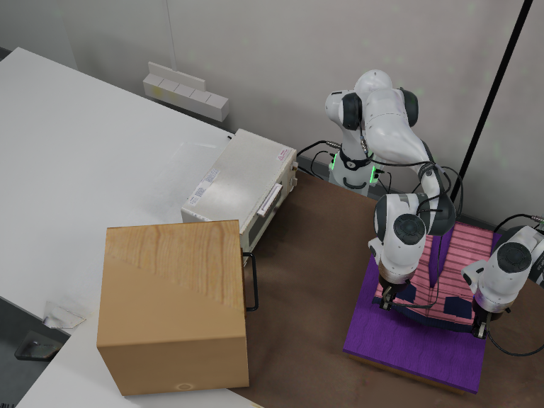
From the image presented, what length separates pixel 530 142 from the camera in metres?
2.461

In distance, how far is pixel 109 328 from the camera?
1492 millimetres

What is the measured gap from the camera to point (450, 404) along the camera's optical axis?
1723 millimetres

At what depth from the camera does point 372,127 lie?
5.206 feet

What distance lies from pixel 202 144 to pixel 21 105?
71.2 centimetres

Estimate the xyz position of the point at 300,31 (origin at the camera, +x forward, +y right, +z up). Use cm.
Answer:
(255.4, 11.5, 69.0)

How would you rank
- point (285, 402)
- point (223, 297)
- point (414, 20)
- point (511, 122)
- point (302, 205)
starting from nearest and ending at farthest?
1. point (223, 297)
2. point (285, 402)
3. point (302, 205)
4. point (414, 20)
5. point (511, 122)

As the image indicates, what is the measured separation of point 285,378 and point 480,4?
1370 mm

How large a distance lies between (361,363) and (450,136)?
1.199 metres

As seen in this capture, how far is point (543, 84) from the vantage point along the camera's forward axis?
2.247 m

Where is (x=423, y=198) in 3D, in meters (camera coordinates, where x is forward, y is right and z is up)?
(1.460, 0.346, 0.012)

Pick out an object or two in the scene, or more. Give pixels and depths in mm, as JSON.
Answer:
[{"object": "white toaster oven", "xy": [261, 161], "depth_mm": 1981}, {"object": "wooden drawer cabinet", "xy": [153, 292], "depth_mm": 1548}]

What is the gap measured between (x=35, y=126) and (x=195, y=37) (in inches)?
34.21

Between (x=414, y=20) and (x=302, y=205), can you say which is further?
(x=414, y=20)

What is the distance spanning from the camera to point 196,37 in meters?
2.843

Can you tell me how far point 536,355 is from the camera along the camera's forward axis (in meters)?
1.807

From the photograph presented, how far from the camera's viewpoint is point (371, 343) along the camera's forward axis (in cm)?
172.2

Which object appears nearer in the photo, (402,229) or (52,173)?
(402,229)
